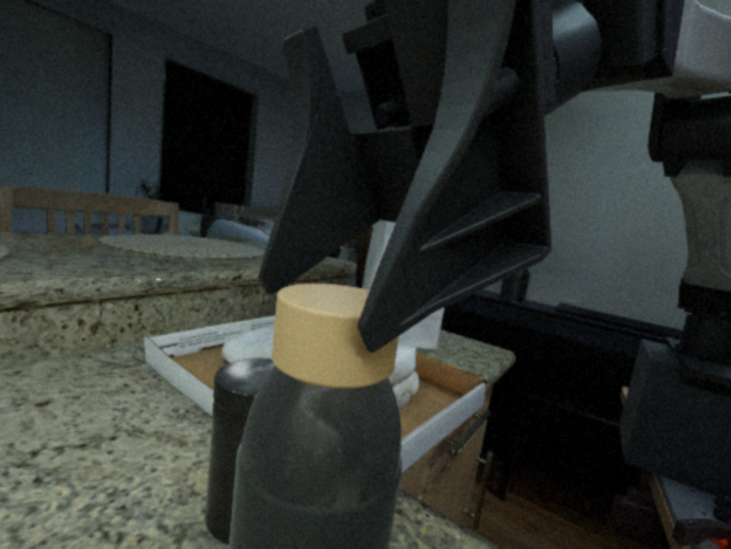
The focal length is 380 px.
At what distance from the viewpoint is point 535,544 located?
4.564ft

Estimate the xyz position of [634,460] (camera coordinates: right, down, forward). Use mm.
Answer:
(399, 275, 551)

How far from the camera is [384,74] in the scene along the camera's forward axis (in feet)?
0.61

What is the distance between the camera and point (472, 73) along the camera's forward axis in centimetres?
10.9

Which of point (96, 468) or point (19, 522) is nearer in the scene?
point (19, 522)

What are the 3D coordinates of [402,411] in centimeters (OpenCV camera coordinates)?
(5.2, 19.0, 52.5)

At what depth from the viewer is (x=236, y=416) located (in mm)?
275

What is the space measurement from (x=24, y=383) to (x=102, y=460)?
21.1 cm

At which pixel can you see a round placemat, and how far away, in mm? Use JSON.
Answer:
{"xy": [126, 240], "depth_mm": 915}

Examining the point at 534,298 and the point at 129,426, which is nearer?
the point at 129,426

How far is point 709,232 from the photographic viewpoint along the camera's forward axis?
44.1cm

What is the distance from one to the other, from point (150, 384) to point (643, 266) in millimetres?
1899

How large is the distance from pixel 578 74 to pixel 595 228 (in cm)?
182.0

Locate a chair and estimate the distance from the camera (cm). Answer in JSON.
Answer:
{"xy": [78, 198], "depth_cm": 114.0}

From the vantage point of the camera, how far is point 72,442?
1.262 feet

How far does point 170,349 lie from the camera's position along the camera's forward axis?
59.3 cm

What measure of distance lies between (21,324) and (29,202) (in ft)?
2.41

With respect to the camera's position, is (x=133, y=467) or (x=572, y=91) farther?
(x=133, y=467)

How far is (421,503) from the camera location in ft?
1.19
